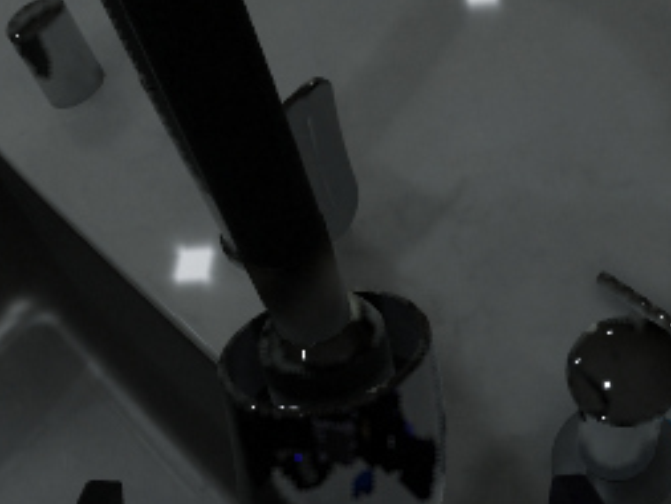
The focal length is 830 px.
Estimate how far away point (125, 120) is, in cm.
51.0
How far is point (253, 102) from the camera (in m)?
0.09
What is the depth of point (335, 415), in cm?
11.7
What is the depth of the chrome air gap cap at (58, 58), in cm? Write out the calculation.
Real span ~ 7.4 cm
Edge pixels: (26, 3), (84, 100)
Apparent span = sqrt((84 - 26)**2 + (100 - 3)**2) = 113 px
Depth = focal length * real span / apparent span = 830 * 7.4 / 113 = 54.4 cm
